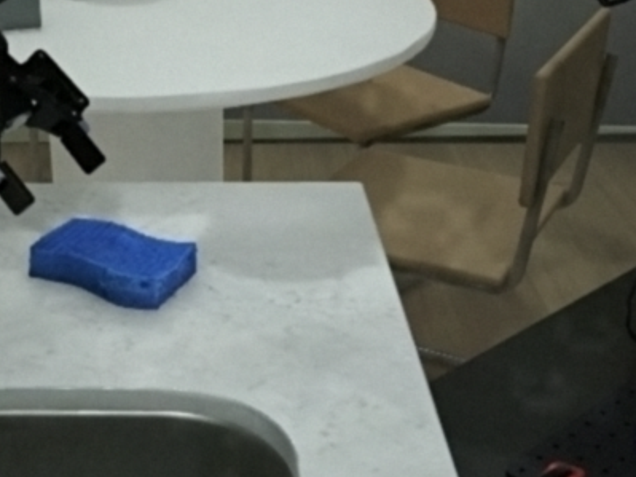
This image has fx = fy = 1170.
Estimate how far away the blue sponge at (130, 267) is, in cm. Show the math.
Real span ≈ 11.9 cm
Edges: (35, 244), (186, 281)
Apparent span = √((186 − 35)² + (281 − 244)²) = 155 px
Distance from the camera = focal length × real span / apparent span = 1170 × 11.9 / 155 = 89.8 cm
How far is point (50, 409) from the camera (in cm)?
78.2
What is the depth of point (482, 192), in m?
2.282
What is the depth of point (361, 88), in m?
2.823
